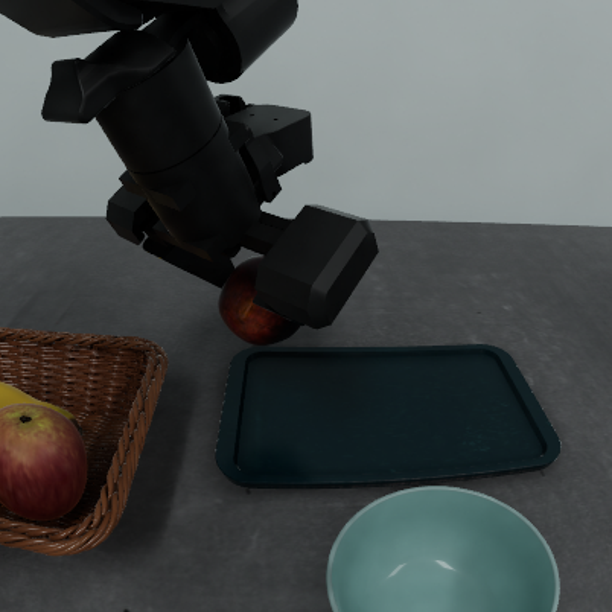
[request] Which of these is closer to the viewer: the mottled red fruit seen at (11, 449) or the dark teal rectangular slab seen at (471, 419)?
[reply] mottled red fruit
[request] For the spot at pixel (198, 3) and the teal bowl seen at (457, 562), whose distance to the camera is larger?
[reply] teal bowl seen at (457, 562)
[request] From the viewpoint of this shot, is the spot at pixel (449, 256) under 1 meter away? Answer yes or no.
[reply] yes
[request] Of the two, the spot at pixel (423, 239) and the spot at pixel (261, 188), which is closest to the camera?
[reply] spot at pixel (261, 188)
